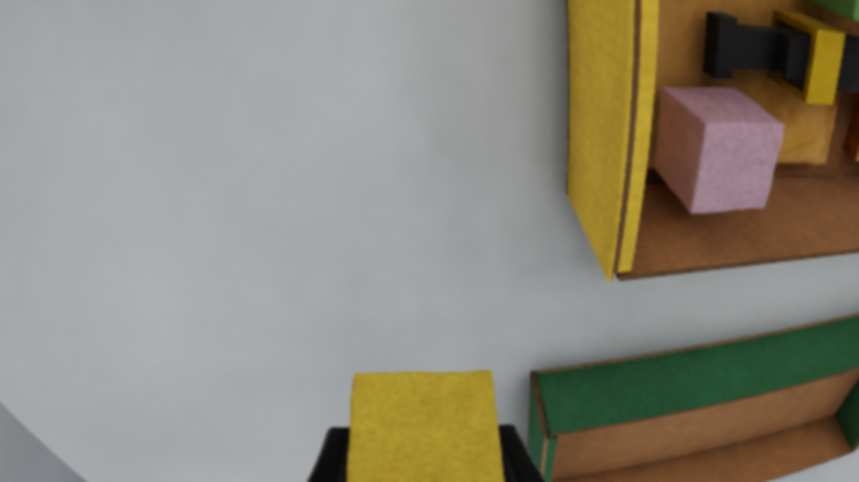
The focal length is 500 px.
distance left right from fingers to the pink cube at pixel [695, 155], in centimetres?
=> 9.1 right
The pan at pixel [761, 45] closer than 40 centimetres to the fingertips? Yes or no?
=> Yes
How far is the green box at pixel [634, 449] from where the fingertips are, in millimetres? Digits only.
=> 290
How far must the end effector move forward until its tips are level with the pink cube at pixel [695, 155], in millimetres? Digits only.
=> 60
